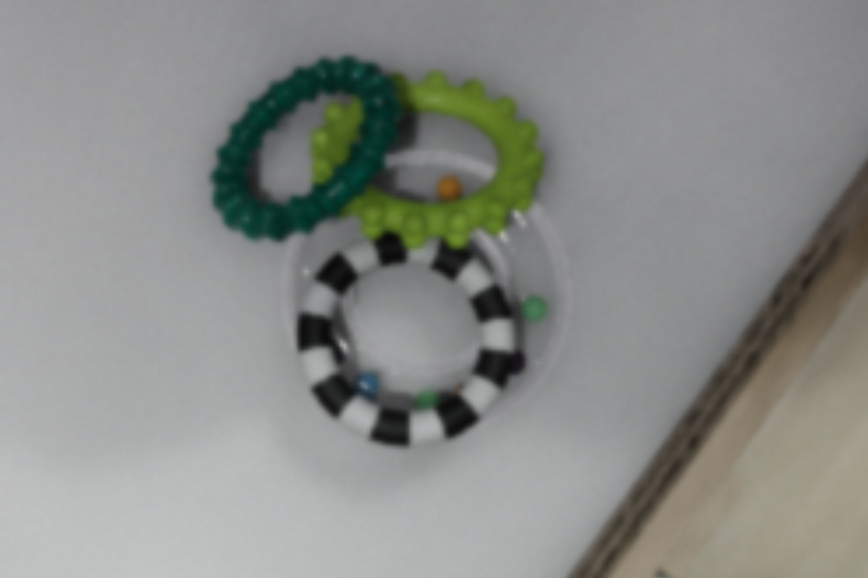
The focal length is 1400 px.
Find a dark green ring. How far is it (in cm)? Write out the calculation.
Position in the image: (229, 162)
Edge pixels: (224, 219), (389, 77)
Span in the image = sqrt((389 - 224)^2 + (219 - 77)^2) = 218 px
Real span ≈ 6.3 cm
Distance from the camera = focal length * real span / span in the image = 1400 * 6.3 / 218 = 40.5 cm
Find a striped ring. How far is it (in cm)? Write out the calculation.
Position in the image: (481, 380)
Edge pixels: (297, 339), (513, 339)
Span in the image = 513 - 297 = 216 px
Real span ≈ 6.0 cm
Distance from the camera = focal length * real span / span in the image = 1400 * 6.0 / 216 = 38.9 cm
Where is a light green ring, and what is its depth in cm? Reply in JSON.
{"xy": [509, 141], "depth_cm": 40.6}
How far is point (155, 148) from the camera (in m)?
0.44
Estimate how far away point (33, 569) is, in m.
0.41
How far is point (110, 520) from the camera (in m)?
0.41
